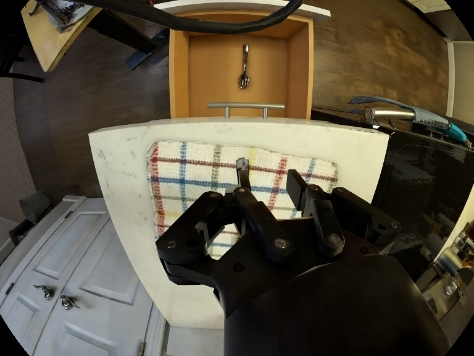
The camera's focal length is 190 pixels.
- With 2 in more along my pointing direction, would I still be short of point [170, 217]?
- yep
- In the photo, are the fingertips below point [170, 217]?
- Nope.
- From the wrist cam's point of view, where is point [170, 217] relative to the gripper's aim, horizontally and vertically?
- Roughly 5.1 in to the left and 3.9 in down.
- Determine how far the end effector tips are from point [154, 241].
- Estimated at 9.7 in.
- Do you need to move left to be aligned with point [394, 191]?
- nope
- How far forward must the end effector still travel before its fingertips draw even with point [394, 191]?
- It's 3.5 in.
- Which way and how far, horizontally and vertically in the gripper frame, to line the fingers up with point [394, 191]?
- The sideways and vertical offset from the gripper's axis to point [394, 191] is 11.8 in to the right and 2.9 in down.
